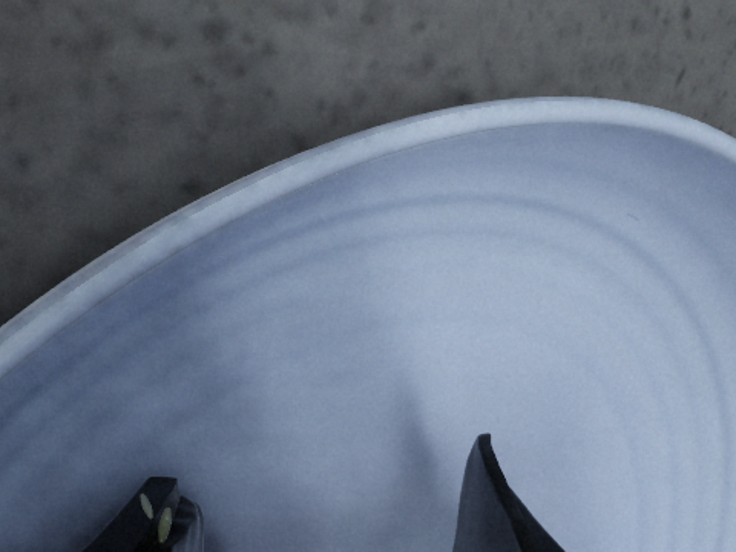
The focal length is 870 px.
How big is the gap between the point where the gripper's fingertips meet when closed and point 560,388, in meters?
0.060

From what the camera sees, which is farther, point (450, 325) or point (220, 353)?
point (450, 325)

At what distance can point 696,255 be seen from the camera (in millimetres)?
155

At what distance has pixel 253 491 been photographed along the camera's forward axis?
13.0 cm

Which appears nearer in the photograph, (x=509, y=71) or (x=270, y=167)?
(x=270, y=167)

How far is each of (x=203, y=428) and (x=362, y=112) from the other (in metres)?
0.050

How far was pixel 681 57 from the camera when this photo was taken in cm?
16.2

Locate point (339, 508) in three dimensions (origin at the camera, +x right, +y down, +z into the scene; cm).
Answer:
(-0.5, 3.7, 14.1)

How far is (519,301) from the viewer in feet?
0.482

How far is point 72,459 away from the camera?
109 millimetres

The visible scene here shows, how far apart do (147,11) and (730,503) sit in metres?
0.163

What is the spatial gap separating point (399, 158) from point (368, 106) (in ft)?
0.078

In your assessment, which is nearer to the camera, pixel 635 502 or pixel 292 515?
pixel 292 515

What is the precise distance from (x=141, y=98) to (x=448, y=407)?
0.239ft

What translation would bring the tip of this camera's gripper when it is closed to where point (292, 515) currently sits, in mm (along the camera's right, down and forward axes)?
(-6, 1, 14)

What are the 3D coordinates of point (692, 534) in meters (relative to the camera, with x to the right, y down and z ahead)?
(0.073, 0.058, 0.198)

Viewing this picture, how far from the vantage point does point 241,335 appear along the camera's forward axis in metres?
0.117

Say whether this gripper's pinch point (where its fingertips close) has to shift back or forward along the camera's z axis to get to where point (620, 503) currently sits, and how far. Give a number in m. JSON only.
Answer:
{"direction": "forward", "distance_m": 0.063}

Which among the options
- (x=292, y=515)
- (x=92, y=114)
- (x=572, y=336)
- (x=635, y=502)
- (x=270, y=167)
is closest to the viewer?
(x=270, y=167)

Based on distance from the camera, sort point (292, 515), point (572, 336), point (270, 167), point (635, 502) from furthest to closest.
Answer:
point (635, 502)
point (572, 336)
point (292, 515)
point (270, 167)

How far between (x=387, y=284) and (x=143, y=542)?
5.1 centimetres

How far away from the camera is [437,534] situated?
0.156 metres

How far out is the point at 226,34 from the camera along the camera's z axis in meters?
0.111

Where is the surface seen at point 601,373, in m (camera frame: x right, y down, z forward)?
(0.044, 0.018, 0.166)

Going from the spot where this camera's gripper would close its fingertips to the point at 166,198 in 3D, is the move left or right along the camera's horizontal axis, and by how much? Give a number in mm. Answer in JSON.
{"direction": "left", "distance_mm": 21}

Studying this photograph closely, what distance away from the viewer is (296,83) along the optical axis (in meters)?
0.119
